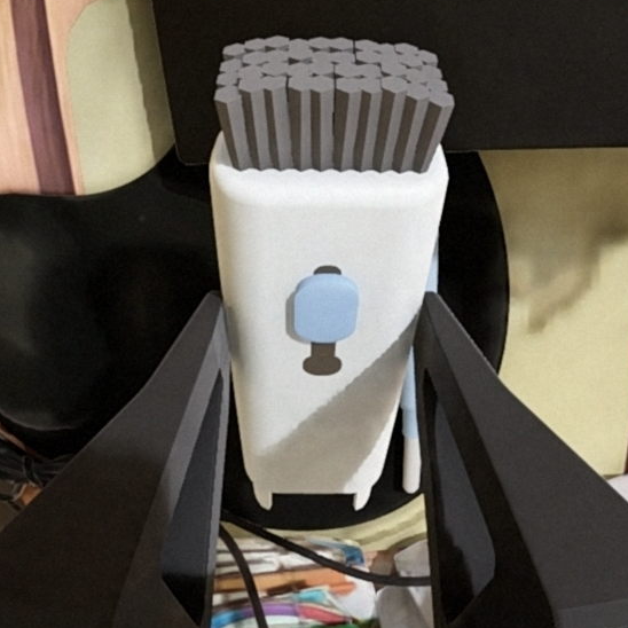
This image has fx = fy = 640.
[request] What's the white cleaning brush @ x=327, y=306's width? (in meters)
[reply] Just about 0.036 meters.
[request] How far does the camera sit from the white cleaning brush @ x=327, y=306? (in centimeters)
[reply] I'd say 10.7 centimeters.
